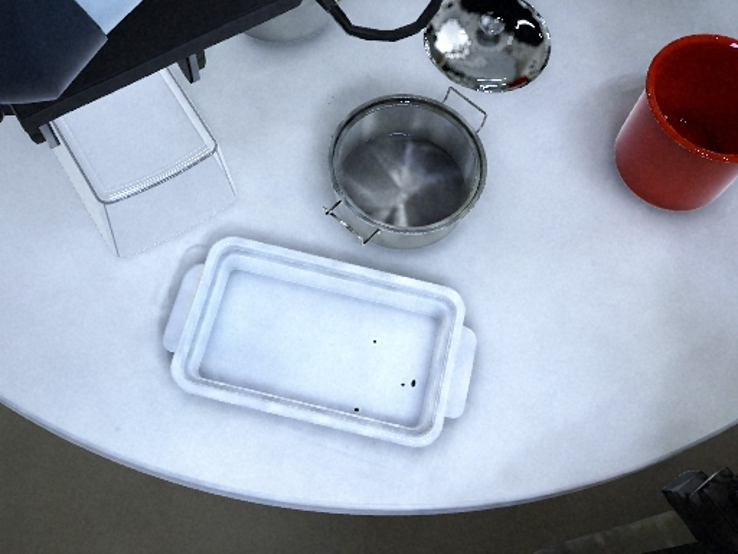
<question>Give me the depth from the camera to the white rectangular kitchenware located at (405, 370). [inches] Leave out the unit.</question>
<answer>20.5</answer>
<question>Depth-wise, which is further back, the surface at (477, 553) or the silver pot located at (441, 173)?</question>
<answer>surface at (477, 553)</answer>
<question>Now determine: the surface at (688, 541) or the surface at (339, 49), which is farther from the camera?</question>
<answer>surface at (339, 49)</answer>
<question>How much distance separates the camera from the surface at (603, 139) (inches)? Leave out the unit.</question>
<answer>23.5</answer>
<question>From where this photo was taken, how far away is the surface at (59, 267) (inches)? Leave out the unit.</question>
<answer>21.0</answer>
